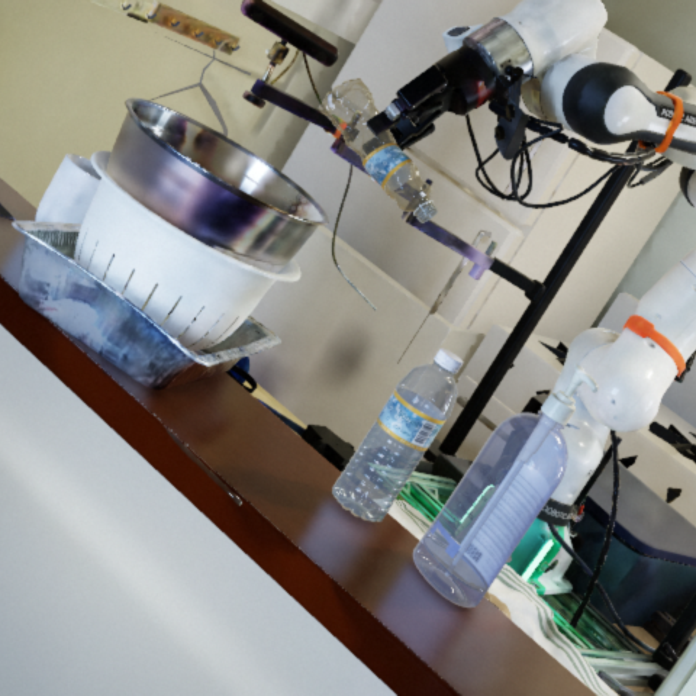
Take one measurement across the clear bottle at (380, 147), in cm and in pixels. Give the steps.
Real size ~ 19.7 cm
Edge pixels: (335, 87), (432, 217)
Size in pixels = sqrt((432 - 335)**2 + (217 - 87)**2) = 162 px
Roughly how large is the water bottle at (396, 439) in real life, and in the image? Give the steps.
Real size ~ 18.0 cm
Edge pixels: (350, 512), (443, 368)
Size in pixels = sqrt((443 - 350)**2 + (512 - 368)**2) = 171 px
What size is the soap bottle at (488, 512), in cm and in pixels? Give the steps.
Real size ~ 21.0 cm
Edge pixels: (436, 591), (552, 419)
Size in pixels = sqrt((552 - 436)**2 + (591 - 419)**2) = 207 px
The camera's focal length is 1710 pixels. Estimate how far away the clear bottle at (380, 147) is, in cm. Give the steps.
Distance from the camera = focal length * real size / size in pixels = 1710 * 19.7 / 162 = 207.9 cm
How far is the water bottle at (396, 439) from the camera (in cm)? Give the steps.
Distance from the camera = focal length * real size / size in pixels = 1710 * 18.0 / 171 = 180.0 cm
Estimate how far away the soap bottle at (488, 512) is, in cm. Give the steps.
Distance from the camera = focal length * real size / size in pixels = 1710 * 21.0 / 207 = 173.5 cm
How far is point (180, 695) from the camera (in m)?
1.751
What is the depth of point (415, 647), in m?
1.566
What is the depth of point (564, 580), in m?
2.691
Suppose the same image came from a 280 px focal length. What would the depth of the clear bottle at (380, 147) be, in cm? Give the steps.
Distance from the camera = focal length * real size / size in pixels = 280 * 19.7 / 162 = 34.0 cm
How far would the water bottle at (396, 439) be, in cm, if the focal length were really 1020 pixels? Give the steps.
Distance from the camera = focal length * real size / size in pixels = 1020 * 18.0 / 171 = 107.4 cm
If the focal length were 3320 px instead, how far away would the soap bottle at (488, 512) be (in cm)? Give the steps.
Distance from the camera = focal length * real size / size in pixels = 3320 * 21.0 / 207 = 336.8 cm
